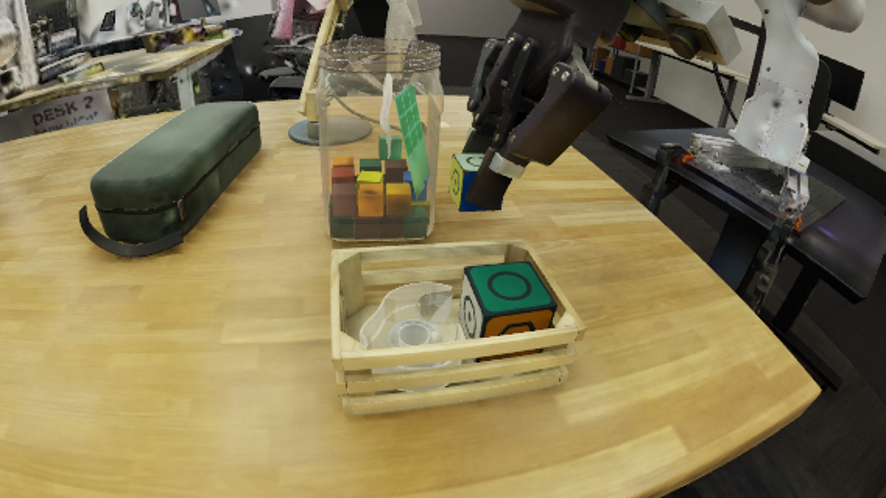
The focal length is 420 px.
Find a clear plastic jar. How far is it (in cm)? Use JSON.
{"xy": [368, 190], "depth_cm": 39.3}
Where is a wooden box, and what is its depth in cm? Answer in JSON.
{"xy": [372, 388], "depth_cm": 24.3}
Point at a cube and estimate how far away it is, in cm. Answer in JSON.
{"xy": [458, 192], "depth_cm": 27.0}
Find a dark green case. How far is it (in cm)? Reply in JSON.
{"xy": [187, 167], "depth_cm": 39.9}
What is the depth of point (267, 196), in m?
0.502
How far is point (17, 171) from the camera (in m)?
0.559
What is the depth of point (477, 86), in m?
0.286
